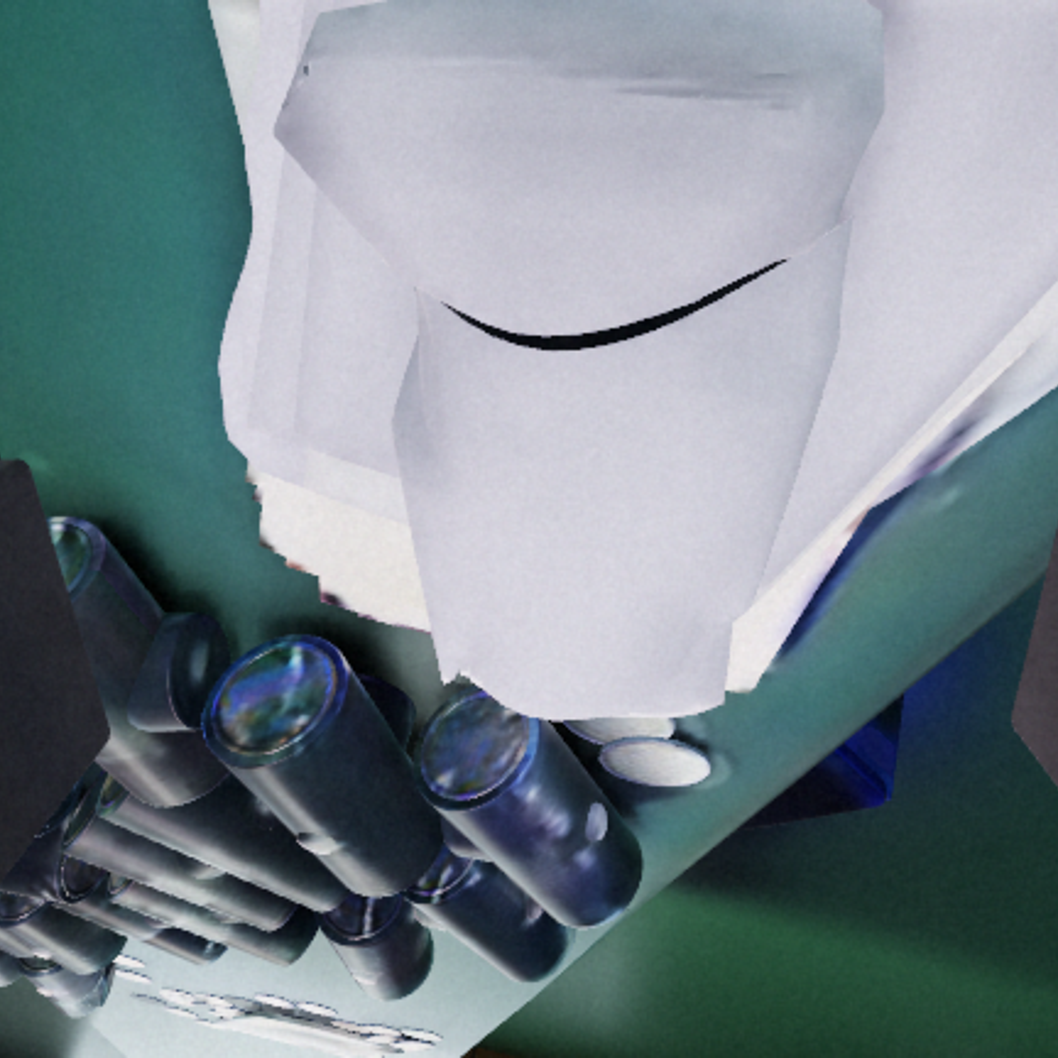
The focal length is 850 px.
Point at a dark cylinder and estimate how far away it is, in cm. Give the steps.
Pixel: (280, 689)
Edge pixels: (276, 817), (406, 695)
Size in the image = sqrt((406 - 276)**2 + (817 - 695)**2) = 178 px
Physical size ~ 6.0 cm
Depth = focal length * physical size / size in the image = 850 * 6.0 / 178 = 28.7 cm
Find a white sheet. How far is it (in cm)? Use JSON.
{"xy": [270, 420], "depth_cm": 20.4}
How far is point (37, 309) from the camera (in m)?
0.20
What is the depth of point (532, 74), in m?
0.07
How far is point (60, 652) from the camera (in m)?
0.07
